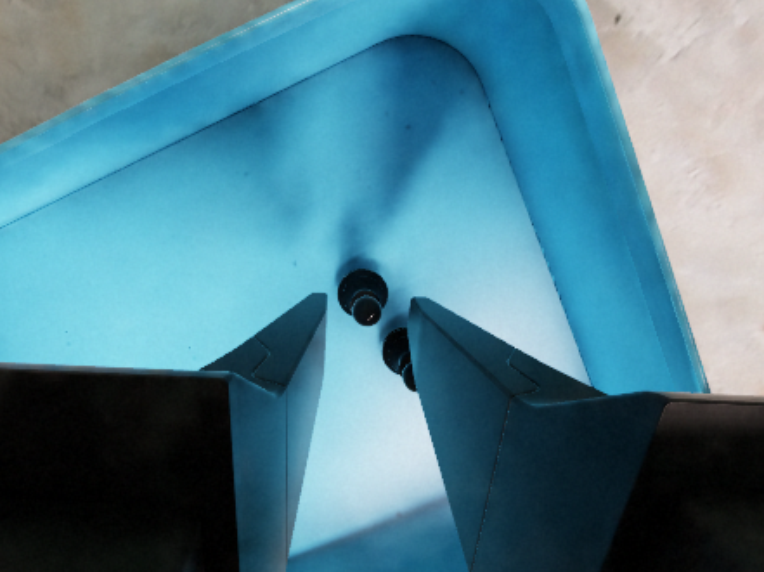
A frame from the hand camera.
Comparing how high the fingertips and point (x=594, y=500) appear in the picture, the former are higher.
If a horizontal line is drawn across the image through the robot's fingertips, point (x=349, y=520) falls below it.
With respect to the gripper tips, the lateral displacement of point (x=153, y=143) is 6.0 cm to the left.
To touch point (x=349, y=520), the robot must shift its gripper 0.3 cm to the left, 8.9 cm down and 1.0 cm forward.
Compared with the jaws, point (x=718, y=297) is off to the right.
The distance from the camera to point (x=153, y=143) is 11.8 cm.
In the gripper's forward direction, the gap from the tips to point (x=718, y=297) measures 2.8 cm.
